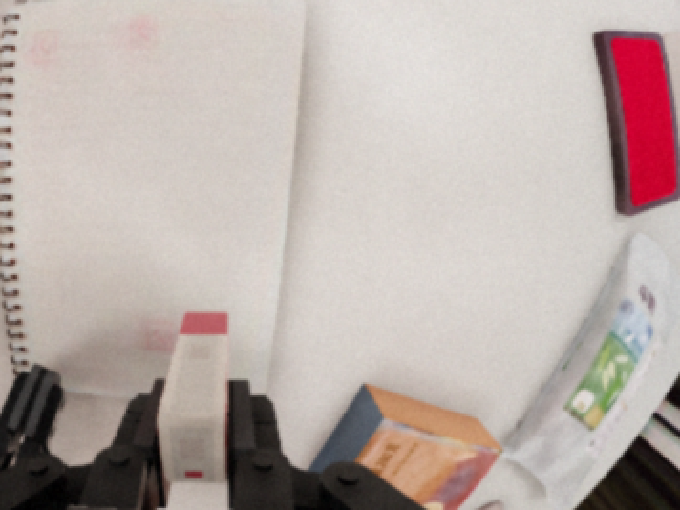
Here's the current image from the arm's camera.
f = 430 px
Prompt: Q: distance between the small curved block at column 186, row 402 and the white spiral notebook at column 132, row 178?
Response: My estimate is 127 mm.

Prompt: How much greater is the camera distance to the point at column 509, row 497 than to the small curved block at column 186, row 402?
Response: 224 mm, approximately.

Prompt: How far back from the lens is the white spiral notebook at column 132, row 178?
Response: 178 mm, roughly.

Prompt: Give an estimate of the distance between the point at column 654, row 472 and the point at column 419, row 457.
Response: Looks like 406 mm.

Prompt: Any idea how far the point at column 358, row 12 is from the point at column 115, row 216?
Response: Roughly 157 mm.

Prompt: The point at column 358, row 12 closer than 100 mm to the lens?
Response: no

